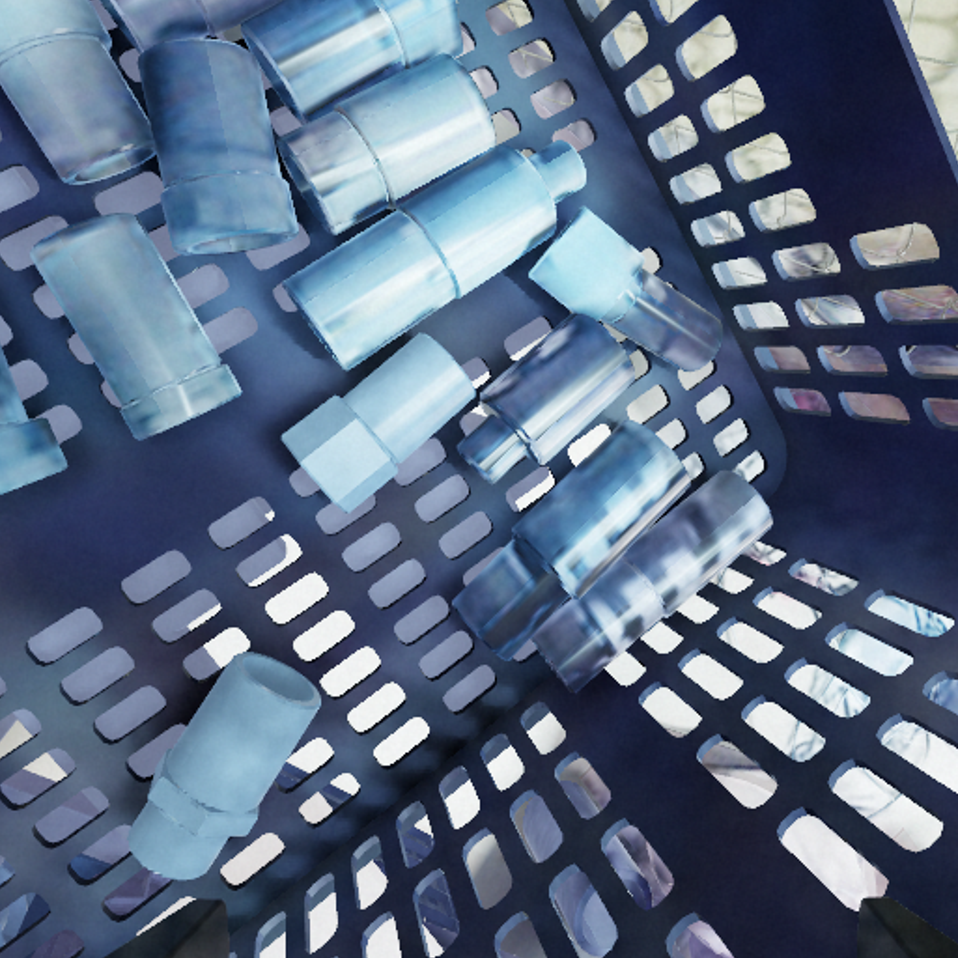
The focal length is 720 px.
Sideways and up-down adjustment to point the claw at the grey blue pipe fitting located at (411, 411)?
Left: 4.4 cm, up: 4.6 cm
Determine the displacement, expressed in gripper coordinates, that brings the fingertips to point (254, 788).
Left: 8.7 cm, down: 6.1 cm, forward: 10.5 cm
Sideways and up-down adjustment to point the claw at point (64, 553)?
Left: 14.6 cm, up: 0.5 cm
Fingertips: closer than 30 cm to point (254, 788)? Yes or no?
Yes
